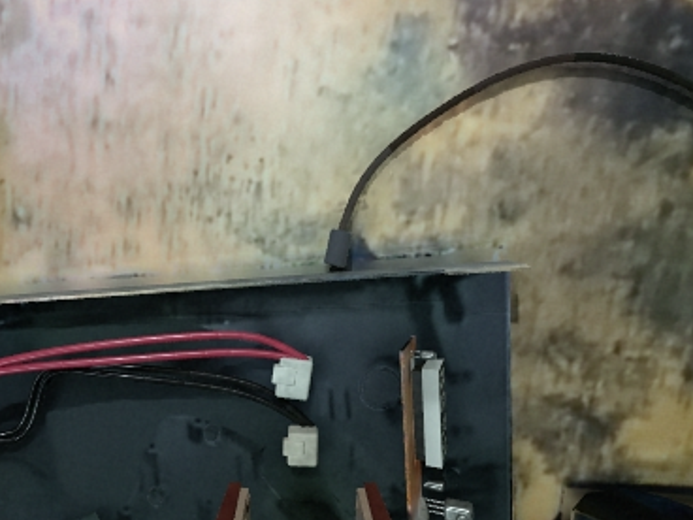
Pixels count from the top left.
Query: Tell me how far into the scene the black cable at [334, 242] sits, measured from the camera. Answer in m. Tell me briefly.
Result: Looking through the camera, the black cable at [334, 242] is about 0.165 m away.
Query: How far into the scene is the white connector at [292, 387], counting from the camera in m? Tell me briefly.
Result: The distance from the camera to the white connector at [292, 387] is 0.162 m.
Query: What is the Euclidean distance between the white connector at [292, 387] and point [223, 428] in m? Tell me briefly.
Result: The direct distance between the white connector at [292, 387] and point [223, 428] works out to 0.036 m.
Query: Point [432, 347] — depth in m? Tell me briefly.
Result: The estimated depth of point [432, 347] from the camera is 0.176 m.
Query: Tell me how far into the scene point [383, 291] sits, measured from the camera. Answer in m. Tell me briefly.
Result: From the lens, point [383, 291] is about 0.171 m away.
